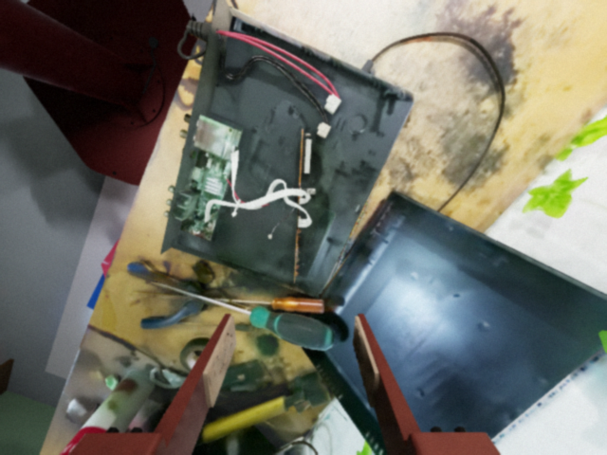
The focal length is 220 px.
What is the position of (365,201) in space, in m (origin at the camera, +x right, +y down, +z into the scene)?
(0.080, -0.034, 0.277)

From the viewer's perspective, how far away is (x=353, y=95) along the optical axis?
242 millimetres

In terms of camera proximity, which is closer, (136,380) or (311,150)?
(311,150)

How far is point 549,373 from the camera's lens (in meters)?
0.19

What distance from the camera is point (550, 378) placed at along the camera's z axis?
0.19 metres

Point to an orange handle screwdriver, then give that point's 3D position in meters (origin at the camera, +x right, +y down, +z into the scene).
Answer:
[314, 304], at (0.015, 0.105, 0.294)

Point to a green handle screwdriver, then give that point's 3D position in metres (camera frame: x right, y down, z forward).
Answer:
[283, 326], at (-0.027, 0.132, 0.288)

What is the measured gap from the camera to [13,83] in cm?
88.6

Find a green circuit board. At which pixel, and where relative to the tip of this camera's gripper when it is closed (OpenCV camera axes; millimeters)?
(211, 134), offset (-94, -167, 95)

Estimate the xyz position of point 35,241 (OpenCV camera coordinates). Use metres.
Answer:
(-1.354, 0.069, 1.090)

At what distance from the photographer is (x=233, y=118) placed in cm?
24.9

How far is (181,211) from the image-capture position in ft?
0.82

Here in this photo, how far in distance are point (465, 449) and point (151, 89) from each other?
3.100 ft

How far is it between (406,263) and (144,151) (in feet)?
2.86

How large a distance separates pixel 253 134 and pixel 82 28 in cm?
85.0

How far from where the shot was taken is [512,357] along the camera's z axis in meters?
0.21

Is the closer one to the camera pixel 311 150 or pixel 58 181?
pixel 311 150

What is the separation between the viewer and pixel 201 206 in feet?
0.90

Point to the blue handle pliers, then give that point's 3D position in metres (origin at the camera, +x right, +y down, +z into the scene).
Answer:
(135, 264), at (-0.235, 0.052, 0.301)

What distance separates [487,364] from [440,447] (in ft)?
0.72

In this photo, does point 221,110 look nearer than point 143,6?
Yes
